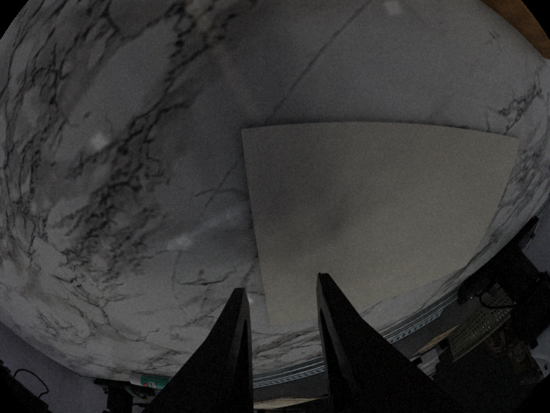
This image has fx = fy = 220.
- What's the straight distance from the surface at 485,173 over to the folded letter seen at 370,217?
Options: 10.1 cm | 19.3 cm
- 10.1 cm
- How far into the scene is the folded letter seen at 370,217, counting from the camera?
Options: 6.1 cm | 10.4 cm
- 10.4 cm
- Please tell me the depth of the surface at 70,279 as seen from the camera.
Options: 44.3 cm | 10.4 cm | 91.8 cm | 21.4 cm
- 10.4 cm
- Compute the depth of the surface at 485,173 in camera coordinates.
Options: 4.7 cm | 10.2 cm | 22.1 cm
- 10.2 cm
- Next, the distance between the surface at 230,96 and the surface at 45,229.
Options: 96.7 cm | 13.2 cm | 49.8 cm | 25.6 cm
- 13.2 cm
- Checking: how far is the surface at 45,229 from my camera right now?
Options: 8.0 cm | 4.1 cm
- 8.0 cm
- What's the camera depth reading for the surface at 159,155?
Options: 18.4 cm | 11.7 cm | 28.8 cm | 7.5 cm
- 7.5 cm
